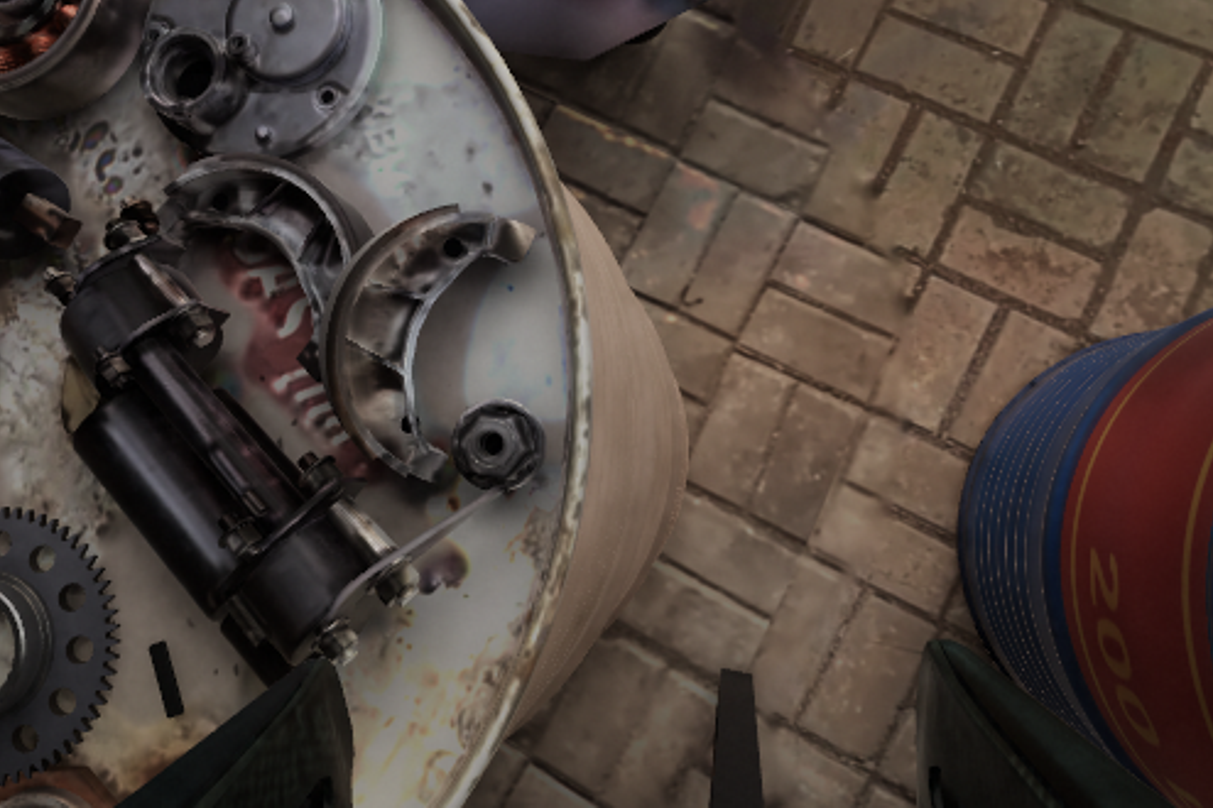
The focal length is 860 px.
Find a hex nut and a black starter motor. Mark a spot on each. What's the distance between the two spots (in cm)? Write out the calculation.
Hex nut: pixel (513, 446), depth ~ 32.9 cm
Black starter motor: pixel (185, 500), depth ~ 33.5 cm
Offset in the image plane ~ 13.0 cm
Depth offset = 33.5 - 32.9 = 0.6 cm
Straight-line distance = sqrt(offset in the image plane**2 + depth offset**2) = sqrt(13.0**2 + 0.6**2) = 13.0 cm
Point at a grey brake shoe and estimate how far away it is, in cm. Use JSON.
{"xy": [241, 187], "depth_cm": 37.6}
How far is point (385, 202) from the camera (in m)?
0.38
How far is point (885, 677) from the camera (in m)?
1.14
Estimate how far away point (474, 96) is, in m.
0.38
